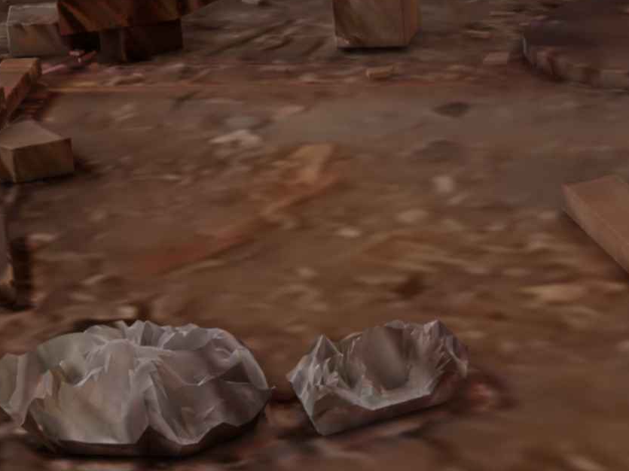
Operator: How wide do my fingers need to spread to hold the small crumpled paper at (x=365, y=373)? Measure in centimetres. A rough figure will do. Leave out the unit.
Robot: 2
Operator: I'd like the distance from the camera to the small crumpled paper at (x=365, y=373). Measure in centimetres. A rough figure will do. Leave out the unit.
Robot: 38
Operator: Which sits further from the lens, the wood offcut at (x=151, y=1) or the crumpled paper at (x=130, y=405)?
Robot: wood offcut
